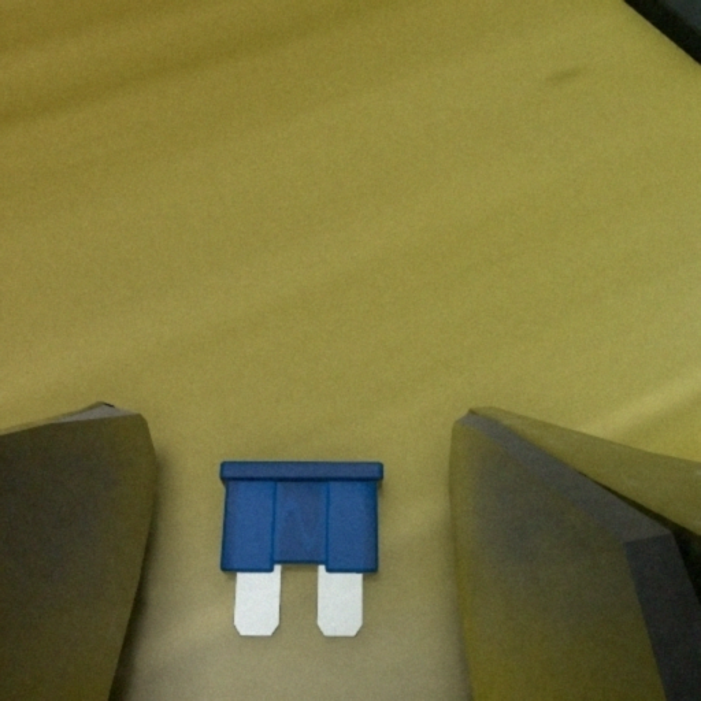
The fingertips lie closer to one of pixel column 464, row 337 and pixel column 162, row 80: pixel column 464, row 337.
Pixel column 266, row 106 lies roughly 66 mm from the fingertips.
